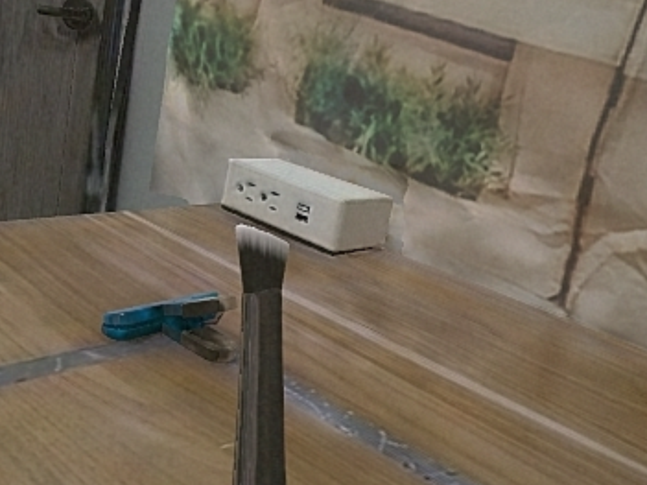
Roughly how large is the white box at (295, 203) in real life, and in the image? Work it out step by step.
True size ≈ 15.4 cm
Endpoints: (224, 179), (386, 234)
Apparent size = √((386 - 224)² + (234 - 179)²) = 171 px
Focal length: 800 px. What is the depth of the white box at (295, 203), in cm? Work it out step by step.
Depth = focal length · true size / apparent size = 800 · 15.4 / 171 = 72.0 cm
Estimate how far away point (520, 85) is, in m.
0.58
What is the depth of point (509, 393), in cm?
44.9
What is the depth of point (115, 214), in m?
0.67
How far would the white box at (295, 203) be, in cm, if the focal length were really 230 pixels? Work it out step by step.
Depth = focal length · true size / apparent size = 230 · 15.4 / 171 = 20.7 cm
